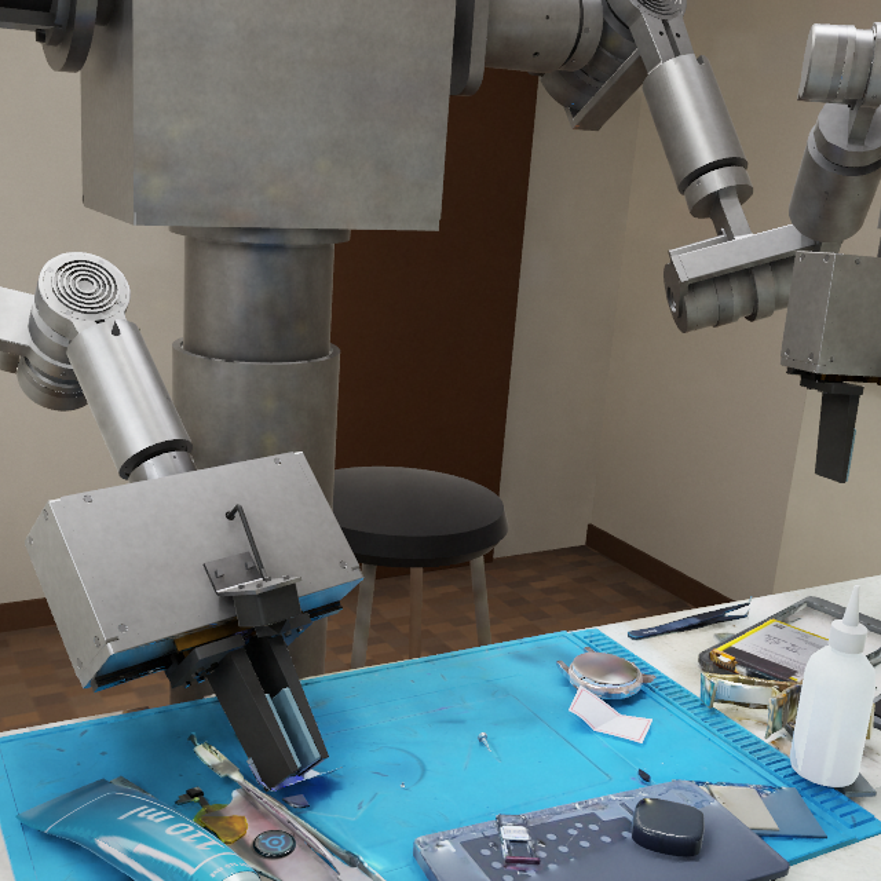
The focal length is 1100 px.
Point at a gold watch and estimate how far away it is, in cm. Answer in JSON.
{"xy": [786, 712], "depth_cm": 62.8}
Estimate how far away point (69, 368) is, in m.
0.64
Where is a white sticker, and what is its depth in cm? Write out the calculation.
Pixel: (609, 723)
Edges: (572, 701), (645, 735)
Size in the image = √((645 − 572)² + (735 − 701)²) = 81 px
True size ≈ 4.4 cm
Distance = focal length × true size ÷ size in the image = 1100 × 4.4 ÷ 81 = 59.8 cm
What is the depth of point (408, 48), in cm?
93.9
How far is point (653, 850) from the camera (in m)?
0.51
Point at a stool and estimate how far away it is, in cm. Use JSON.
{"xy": [464, 518], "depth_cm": 162.9}
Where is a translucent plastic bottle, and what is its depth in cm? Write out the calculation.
Pixel: (836, 716)
Edges: (820, 784), (844, 652)
Size in the image = √((844 − 820)² + (784 − 652)²) = 134 px
True size ≈ 7.2 cm
Distance = focal length × true size ÷ size in the image = 1100 × 7.2 ÷ 134 = 59.1 cm
